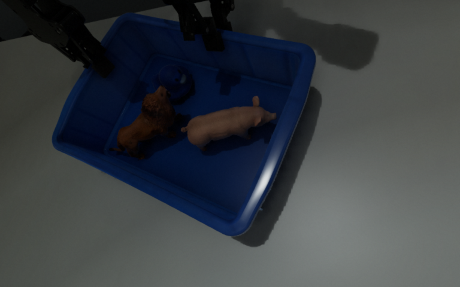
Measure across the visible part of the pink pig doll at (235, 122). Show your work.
Real size ~ 8.7 cm
Opposite edges: (188, 139), (269, 111)
Size in pixels = sqrt((269 - 188)**2 + (139 - 111)**2) = 86 px
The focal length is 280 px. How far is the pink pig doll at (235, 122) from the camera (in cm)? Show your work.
Depth = focal length * real size / size in pixels = 280 * 8.7 / 86 = 28.3 cm
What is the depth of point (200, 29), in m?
0.262
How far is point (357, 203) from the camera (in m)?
0.268
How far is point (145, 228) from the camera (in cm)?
33.2
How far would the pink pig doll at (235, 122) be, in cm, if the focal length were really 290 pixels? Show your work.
Depth = focal length * real size / size in pixels = 290 * 8.7 / 86 = 29.3 cm
